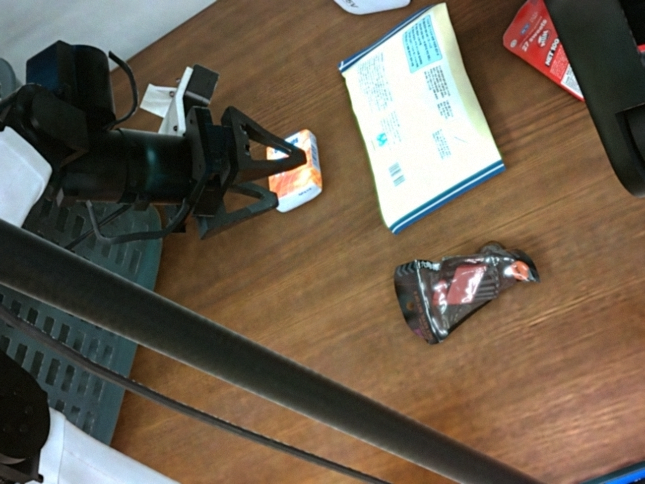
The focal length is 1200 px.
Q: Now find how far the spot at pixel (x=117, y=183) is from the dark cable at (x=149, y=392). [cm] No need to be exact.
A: 42 cm
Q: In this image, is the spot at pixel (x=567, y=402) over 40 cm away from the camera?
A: Yes
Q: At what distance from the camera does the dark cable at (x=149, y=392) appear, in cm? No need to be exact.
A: 56 cm
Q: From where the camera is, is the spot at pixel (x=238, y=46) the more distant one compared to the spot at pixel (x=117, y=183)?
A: Yes
